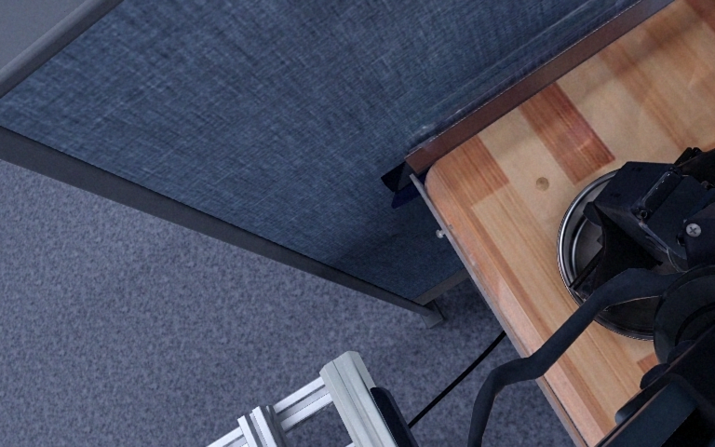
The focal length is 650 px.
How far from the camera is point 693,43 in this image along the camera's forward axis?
0.398 m

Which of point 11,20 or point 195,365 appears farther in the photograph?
point 195,365

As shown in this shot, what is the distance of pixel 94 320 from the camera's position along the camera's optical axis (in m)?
1.249

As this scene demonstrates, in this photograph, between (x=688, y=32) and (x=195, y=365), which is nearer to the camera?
(x=688, y=32)

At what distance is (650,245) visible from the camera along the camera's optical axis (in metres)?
0.303

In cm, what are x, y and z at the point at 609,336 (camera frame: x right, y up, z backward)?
(14.6, -6.5, -37.8)

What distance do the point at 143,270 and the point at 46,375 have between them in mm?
284

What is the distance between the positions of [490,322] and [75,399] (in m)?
0.785

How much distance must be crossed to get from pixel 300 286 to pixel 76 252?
0.499m

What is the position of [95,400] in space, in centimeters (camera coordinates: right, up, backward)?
(-48.4, -32.8, -120.7)

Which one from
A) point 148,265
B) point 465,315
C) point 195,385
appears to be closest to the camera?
point 465,315

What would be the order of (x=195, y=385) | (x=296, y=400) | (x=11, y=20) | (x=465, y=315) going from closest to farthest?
(x=11, y=20), (x=296, y=400), (x=465, y=315), (x=195, y=385)

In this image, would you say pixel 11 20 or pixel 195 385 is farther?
pixel 195 385

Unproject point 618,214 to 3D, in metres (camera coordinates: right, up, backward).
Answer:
(0.118, 0.004, -0.296)

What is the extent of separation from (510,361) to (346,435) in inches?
35.24

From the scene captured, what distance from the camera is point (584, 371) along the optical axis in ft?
1.242

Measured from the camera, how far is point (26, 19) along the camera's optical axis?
0.260 meters

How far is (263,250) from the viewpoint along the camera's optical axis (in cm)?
51.6

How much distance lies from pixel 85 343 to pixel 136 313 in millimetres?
124

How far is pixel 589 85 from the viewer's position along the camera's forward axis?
414 mm

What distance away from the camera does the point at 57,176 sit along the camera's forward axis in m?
0.324

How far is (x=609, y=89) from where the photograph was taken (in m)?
0.410

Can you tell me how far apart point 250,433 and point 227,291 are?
732 mm
